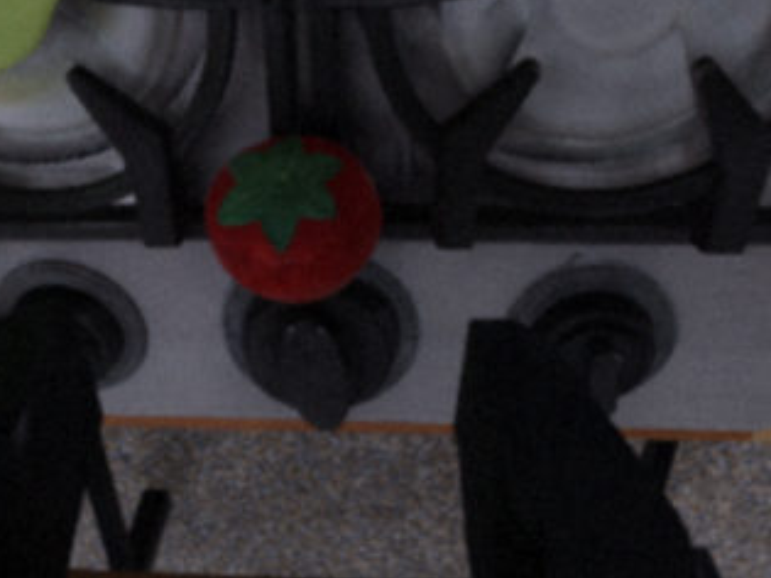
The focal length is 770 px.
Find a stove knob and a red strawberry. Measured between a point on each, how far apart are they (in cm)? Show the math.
Stove knob: at (329, 358), depth ≈ 21.1 cm
Red strawberry: at (287, 233), depth ≈ 16.2 cm
Offset across the image ≈ 3.2 cm
Depth offset = 21.1 - 16.2 = 4.9 cm
Distance = √(offset across the image² + depth offset²) = √(3.2² + 4.9²) = 5.9 cm
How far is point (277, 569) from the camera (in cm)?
115.4
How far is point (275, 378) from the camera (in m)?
0.229
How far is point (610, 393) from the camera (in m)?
0.209
